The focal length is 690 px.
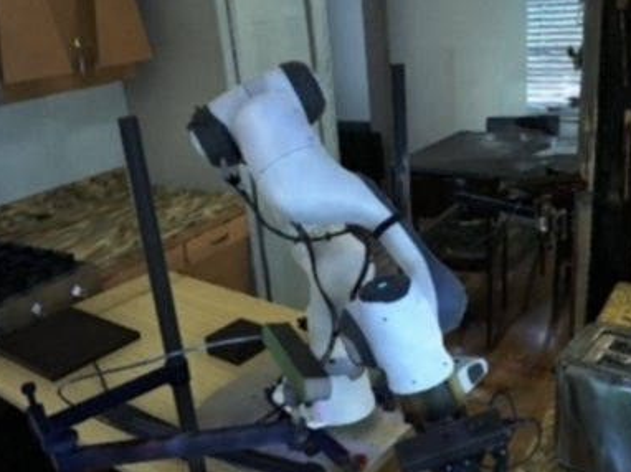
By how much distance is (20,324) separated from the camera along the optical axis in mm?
2029

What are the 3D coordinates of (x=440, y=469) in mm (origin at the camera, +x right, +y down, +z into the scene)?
(162, 303, 879)

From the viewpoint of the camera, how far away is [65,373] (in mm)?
1688

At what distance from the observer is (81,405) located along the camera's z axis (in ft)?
3.61

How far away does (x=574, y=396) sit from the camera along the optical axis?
101.6 cm

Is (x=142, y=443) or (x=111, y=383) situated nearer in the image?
(x=142, y=443)

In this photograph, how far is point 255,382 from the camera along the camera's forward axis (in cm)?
159.1

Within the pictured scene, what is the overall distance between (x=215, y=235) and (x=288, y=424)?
74.29 inches

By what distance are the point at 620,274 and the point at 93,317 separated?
142.4 cm

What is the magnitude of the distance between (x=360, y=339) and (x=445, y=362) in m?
0.11

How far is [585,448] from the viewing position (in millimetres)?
1031

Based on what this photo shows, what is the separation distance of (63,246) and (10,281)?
37.5 cm

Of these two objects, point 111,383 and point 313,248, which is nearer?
point 313,248

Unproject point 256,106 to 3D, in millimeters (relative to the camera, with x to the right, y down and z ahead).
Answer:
(-80, -179, 962)

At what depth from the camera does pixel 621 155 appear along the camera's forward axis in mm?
1640

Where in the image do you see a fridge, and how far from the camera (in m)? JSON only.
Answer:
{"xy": [585, 205], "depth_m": 1.739}

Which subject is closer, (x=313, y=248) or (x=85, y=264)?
(x=313, y=248)

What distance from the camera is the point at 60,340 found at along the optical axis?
6.023ft
